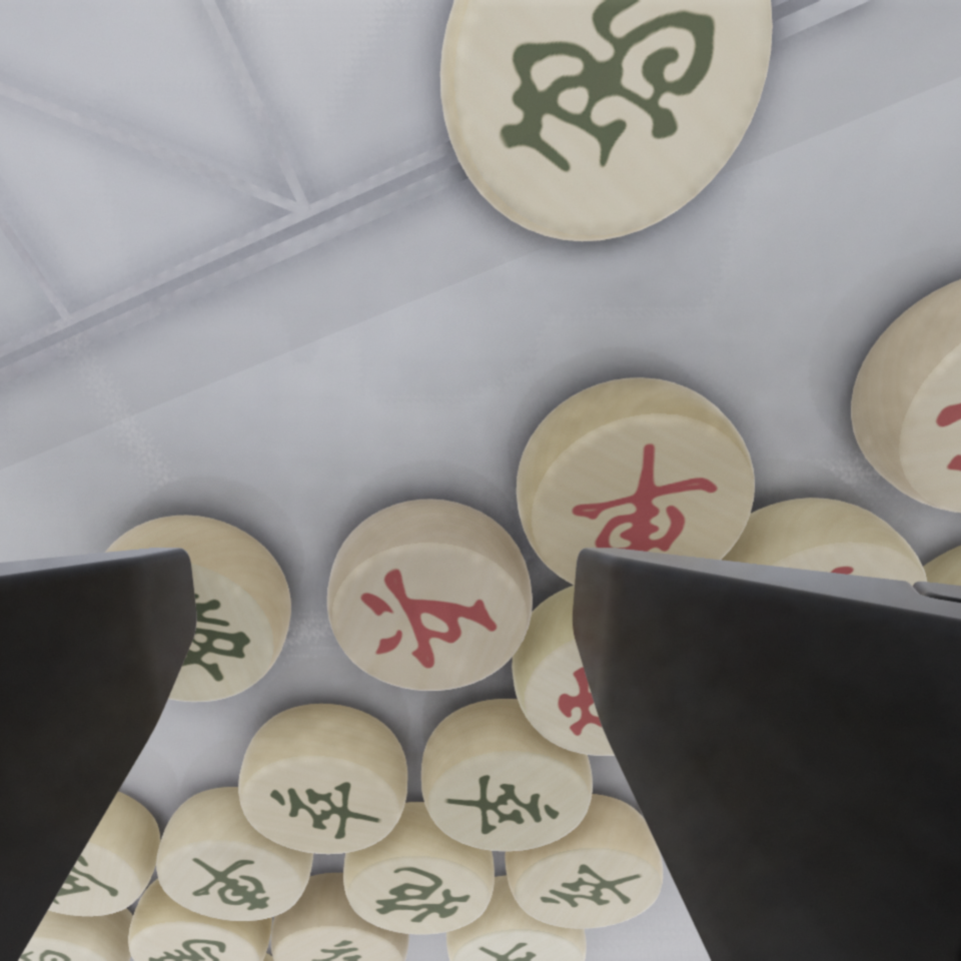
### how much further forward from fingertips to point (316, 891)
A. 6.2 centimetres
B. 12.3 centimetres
A. 6.2 centimetres

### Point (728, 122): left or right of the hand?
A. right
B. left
A. right

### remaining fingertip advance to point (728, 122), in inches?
0.5 inches

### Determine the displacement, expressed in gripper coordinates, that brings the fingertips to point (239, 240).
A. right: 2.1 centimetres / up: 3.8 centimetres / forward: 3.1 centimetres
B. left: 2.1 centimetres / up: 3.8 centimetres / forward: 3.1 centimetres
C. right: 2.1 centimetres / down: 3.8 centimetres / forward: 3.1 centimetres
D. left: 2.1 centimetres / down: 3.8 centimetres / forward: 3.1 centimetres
B. left: 2.1 centimetres / up: 3.8 centimetres / forward: 3.1 centimetres

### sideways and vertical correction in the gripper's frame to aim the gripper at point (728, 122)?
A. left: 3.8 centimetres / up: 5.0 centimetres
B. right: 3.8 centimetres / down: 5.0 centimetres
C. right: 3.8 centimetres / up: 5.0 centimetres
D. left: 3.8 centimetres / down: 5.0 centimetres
C. right: 3.8 centimetres / up: 5.0 centimetres

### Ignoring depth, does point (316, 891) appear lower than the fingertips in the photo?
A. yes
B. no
A. yes

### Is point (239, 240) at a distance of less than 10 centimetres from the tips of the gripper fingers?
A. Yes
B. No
A. Yes

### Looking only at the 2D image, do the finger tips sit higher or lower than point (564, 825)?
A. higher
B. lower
A. higher

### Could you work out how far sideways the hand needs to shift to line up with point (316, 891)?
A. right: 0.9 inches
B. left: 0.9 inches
B. left: 0.9 inches

